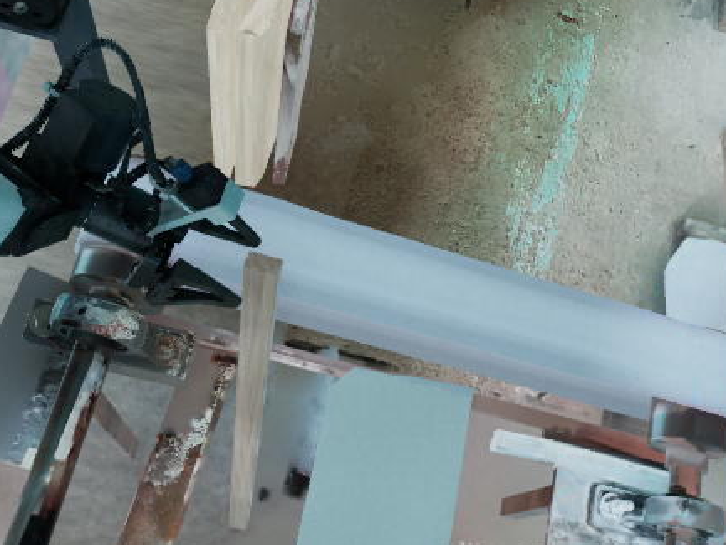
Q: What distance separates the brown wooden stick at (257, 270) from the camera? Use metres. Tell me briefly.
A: The camera is 0.787 metres from the brown wooden stick at (257, 270).
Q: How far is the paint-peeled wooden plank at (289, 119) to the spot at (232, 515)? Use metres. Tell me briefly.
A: About 0.754 metres.
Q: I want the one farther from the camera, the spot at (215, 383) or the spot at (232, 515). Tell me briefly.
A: That's the spot at (232, 515).
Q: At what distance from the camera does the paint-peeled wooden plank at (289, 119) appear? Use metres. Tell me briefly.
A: Maybe 1.584 metres.
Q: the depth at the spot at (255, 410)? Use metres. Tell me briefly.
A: Looks like 1.074 metres.
